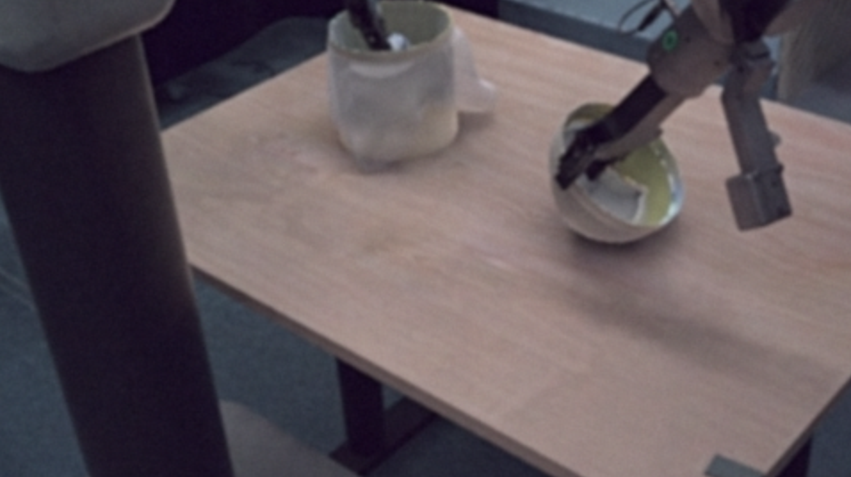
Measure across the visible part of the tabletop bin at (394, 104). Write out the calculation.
Real span ≈ 18.1 cm
Edge pixels: (384, 0), (428, 154)
Span in the image = √((428 − 384)² + (154 − 0)²) = 160 px
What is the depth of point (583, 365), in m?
0.972
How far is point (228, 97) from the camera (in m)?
2.730
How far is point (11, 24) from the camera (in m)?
0.772
